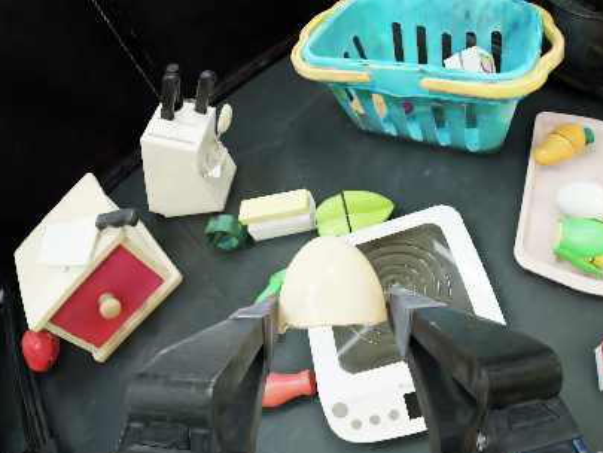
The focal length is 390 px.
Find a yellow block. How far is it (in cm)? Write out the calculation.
Location: (249, 212)
Edges: (239, 212), (308, 201)
Size in pixels = √((308 − 239)² + (212 − 201)²) = 70 px
True size ≈ 7.6 cm
Distance from the camera = focal length × true size / size in pixels = 390 × 7.6 / 70 = 42.3 cm
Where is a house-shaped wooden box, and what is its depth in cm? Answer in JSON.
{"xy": [110, 277], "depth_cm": 36.6}
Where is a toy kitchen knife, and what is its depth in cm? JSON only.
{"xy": [170, 82], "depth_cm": 35.0}
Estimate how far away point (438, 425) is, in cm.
10.0
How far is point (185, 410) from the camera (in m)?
0.070
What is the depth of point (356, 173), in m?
0.436
